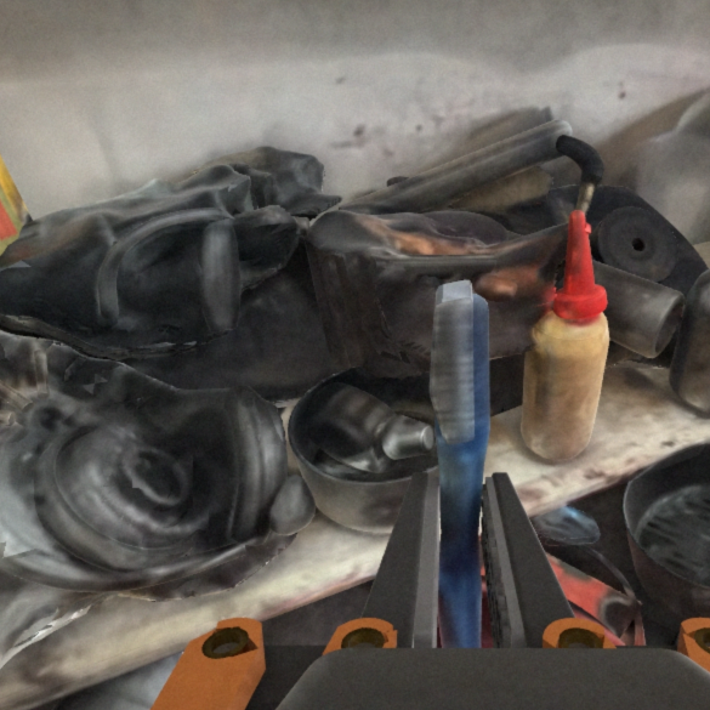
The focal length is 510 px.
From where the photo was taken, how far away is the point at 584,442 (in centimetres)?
25.1

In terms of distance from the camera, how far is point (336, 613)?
0.283 metres

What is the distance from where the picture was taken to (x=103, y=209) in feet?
0.895

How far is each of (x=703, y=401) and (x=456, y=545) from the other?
0.208 metres

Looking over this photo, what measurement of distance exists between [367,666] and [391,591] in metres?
0.068

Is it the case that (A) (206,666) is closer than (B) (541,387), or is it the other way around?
(A) (206,666)

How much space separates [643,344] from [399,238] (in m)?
0.138

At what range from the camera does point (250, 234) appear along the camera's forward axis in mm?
266

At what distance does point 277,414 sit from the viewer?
0.232m

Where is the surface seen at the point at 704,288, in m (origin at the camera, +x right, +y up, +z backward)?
(0.183, 0.035, -0.240)

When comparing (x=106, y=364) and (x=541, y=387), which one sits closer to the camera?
(x=541, y=387)

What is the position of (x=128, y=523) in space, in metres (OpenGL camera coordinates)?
(-0.077, -0.060, -0.199)

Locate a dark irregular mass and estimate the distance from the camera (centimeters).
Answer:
[128, 279], 26.7 centimeters

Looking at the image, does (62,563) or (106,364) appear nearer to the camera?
(62,563)

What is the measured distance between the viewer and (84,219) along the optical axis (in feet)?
0.828

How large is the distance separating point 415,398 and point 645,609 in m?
0.168

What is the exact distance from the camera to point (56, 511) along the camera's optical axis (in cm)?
19.2

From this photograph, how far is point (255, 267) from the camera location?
11.26 inches
